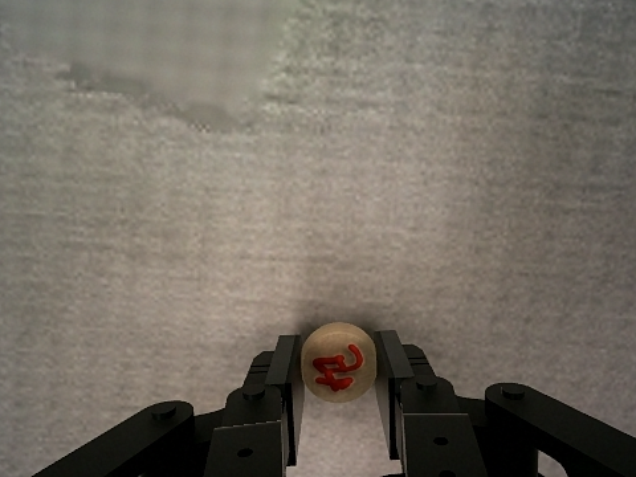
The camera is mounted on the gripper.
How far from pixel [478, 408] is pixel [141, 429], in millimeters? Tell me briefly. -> Close to 72 millimeters.
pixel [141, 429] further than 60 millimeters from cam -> Yep
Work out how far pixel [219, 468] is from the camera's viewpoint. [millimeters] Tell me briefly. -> About 78 millimeters from the camera.
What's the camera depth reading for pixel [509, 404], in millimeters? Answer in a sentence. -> The depth is 100 millimeters.
